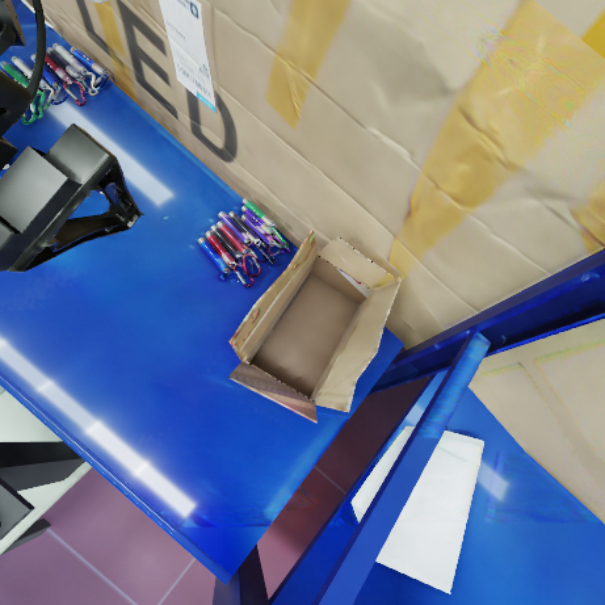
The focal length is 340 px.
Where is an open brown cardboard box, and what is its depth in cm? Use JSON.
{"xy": [326, 340], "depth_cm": 53.1}
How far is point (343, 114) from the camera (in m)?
0.354
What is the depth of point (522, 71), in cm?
24.5
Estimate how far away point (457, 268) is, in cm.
41.1
